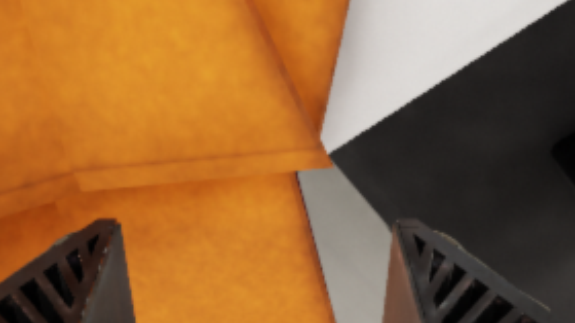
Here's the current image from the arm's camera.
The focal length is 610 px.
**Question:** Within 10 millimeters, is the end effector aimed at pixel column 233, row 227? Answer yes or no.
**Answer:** No

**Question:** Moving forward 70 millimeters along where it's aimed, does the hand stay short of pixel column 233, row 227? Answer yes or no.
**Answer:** No

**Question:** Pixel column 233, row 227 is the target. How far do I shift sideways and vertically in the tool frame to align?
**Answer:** Left 8 millimeters / down 26 millimeters

